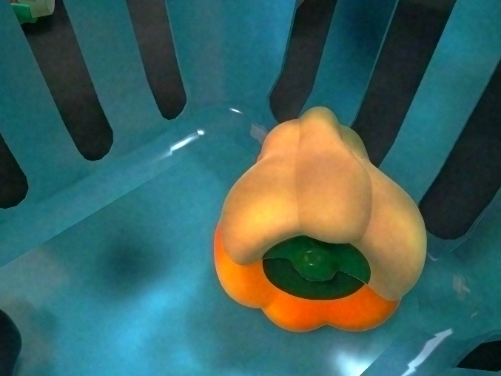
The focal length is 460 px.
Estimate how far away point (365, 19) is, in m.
0.128
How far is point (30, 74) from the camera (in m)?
0.135
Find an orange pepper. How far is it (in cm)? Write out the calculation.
Pixel: (320, 203)
Opposite edges: (241, 176), (408, 290)
Span in pixels = √((408 - 241)² + (290 - 176)²) = 202 px
Physical span ≈ 4.4 cm
Depth = focal length · physical span / span in pixels = 460 · 4.4 / 202 = 10.0 cm
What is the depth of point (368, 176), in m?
0.101
